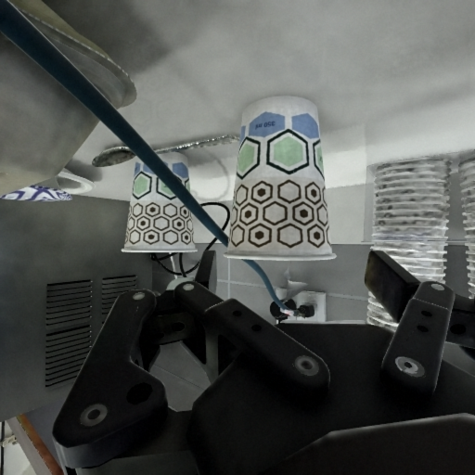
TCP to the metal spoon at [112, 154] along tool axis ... 17 centimetres
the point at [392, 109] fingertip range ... 15 centimetres
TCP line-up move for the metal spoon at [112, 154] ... 17 centimetres to the left; 5 centimetres up
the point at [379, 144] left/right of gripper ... right
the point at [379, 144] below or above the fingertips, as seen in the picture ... above
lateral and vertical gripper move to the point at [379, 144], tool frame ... 12 centimetres to the right; 6 centimetres up
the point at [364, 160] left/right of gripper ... right
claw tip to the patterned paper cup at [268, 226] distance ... 3 centimetres
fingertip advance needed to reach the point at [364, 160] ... 21 centimetres
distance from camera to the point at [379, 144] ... 29 centimetres
